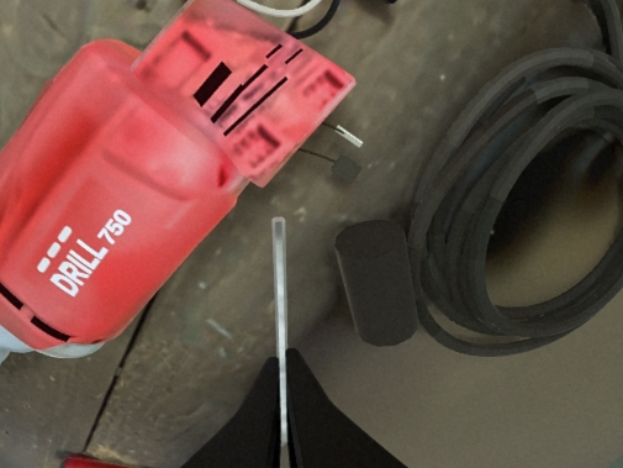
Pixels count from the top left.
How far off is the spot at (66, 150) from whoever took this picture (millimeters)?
roughly 107 mm

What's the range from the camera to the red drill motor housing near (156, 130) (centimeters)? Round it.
roughly 11 cm

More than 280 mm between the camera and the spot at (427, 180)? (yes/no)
no

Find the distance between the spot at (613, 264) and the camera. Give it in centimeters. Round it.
roughly 22 cm

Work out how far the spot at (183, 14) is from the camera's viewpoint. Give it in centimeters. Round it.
roughly 11 cm

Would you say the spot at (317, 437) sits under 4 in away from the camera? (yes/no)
yes

